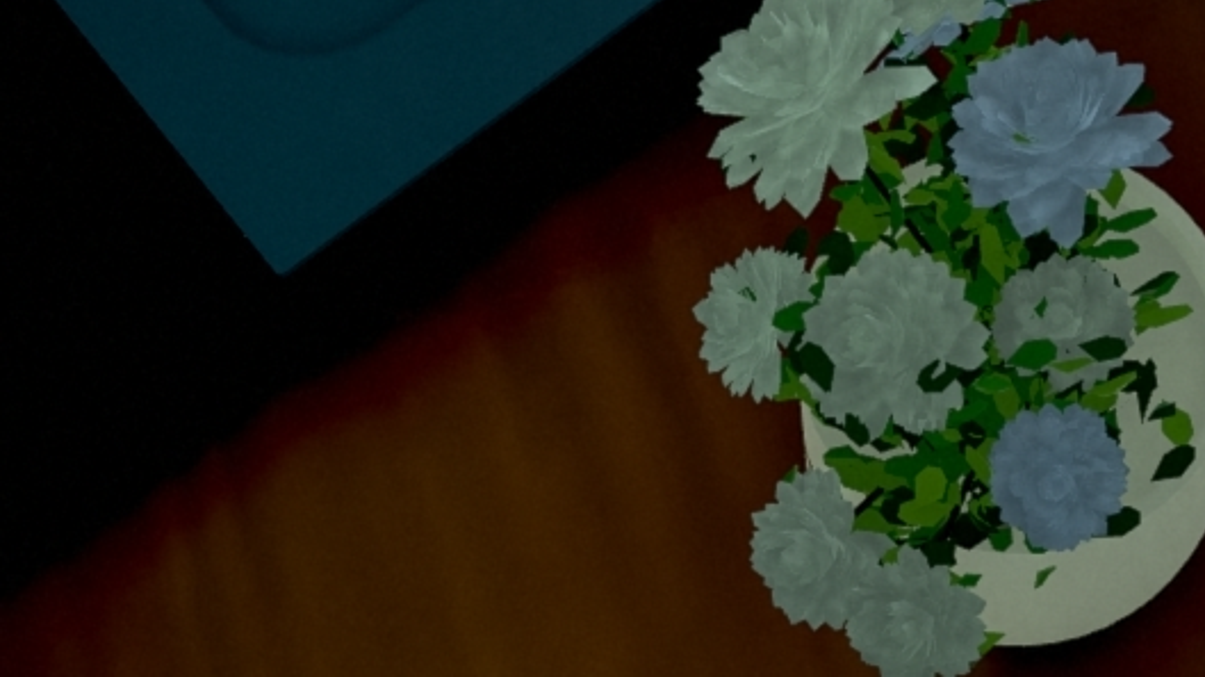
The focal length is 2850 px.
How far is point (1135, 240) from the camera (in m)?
0.693
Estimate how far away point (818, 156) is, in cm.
61.3
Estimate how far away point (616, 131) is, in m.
0.776
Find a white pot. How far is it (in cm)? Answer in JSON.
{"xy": [1074, 324], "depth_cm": 62.3}
